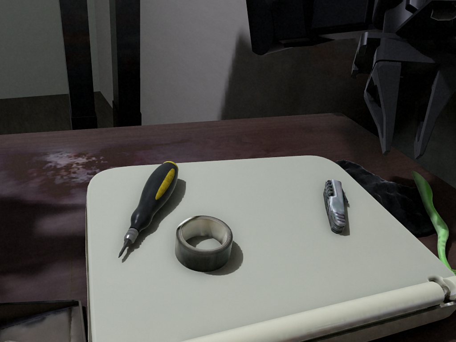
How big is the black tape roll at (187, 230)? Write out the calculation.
Actual size ≈ 3.8 cm
Edges: (175, 241), (231, 245)
Apparent size = √((231 − 175)² + (245 − 241)²) = 56 px
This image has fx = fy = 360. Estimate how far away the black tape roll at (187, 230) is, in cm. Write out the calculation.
Distance = focal length × actual size ÷ apparent size = 360 × 3.8 ÷ 56 = 24.4 cm
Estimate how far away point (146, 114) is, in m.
1.679
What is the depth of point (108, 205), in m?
0.290
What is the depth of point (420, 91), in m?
0.359
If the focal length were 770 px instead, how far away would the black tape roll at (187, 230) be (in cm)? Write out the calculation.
Distance = focal length × actual size ÷ apparent size = 770 × 3.8 ÷ 56 = 52.2 cm
